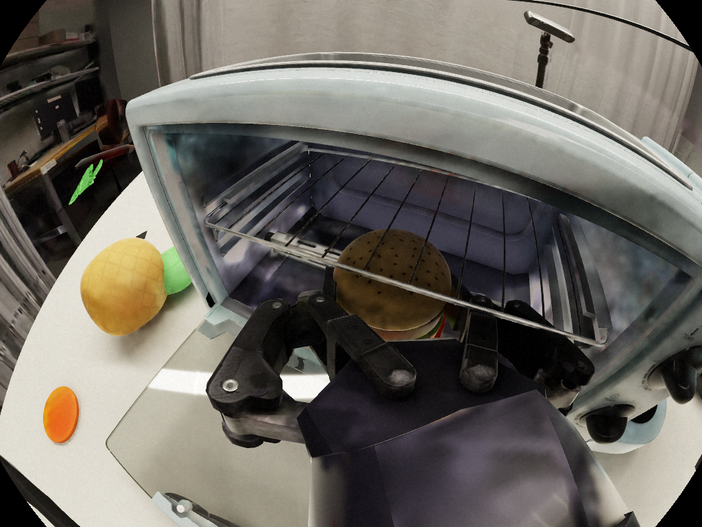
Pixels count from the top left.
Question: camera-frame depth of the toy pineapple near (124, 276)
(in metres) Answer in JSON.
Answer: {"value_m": 0.179}

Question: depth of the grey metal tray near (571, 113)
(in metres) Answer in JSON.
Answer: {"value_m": 0.053}

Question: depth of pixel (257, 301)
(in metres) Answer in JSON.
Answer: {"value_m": 0.219}

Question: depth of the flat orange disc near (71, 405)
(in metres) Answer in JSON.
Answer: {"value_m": 0.141}

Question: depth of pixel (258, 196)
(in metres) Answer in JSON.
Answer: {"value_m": 0.200}

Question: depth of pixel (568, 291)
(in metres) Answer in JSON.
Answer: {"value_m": 0.134}

